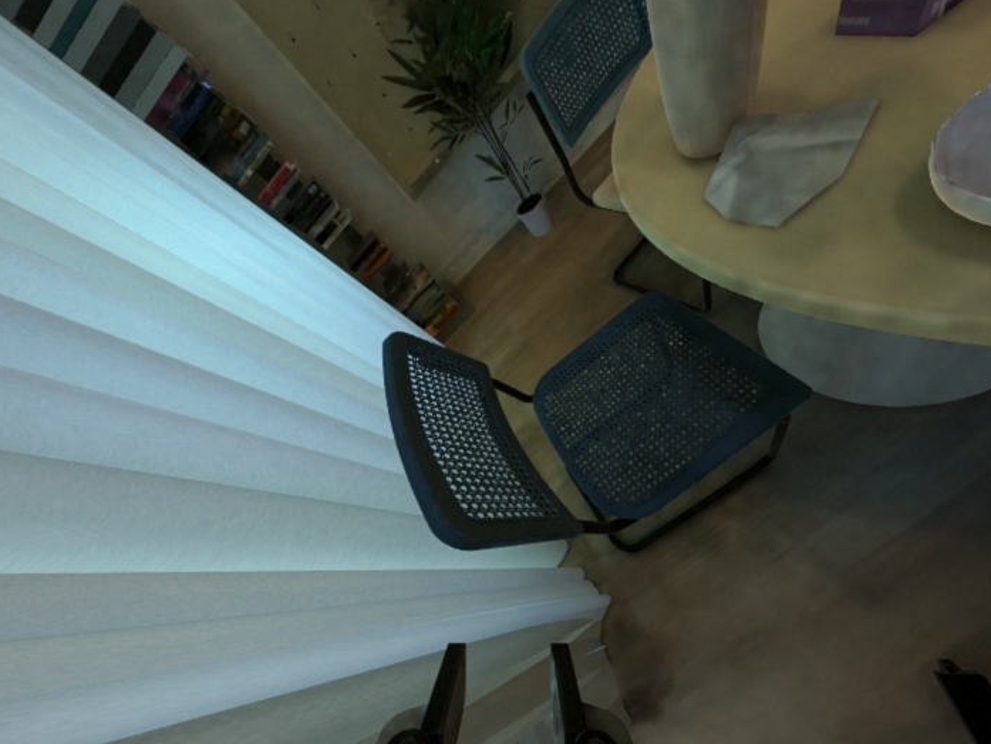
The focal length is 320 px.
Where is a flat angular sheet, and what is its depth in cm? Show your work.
Location: (798, 151)
Opposite edges: (733, 125), (838, 177)
Span in pixels = sqrt((838 - 733)**2 + (177 - 125)**2) = 117 px
Real span ~ 15.0 cm
Depth = focal length * real span / span in pixels = 320 * 15.0 / 117 = 41.0 cm
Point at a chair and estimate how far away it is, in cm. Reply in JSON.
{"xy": [431, 477], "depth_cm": 40.1}
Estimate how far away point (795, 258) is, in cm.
35.8
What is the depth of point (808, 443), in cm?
89.3
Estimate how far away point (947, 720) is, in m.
0.62
